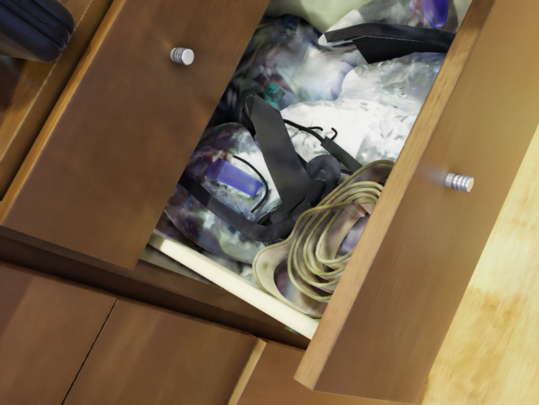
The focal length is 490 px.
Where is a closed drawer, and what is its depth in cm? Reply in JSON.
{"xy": [94, 204], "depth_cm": 37.5}
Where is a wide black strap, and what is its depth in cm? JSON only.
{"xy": [285, 164], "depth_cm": 43.3}
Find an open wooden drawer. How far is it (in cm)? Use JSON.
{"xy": [392, 264], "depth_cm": 33.1}
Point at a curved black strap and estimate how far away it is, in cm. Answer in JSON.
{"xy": [231, 220], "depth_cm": 45.9}
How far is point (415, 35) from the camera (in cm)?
40.6
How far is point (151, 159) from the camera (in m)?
0.403
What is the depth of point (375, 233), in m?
0.314
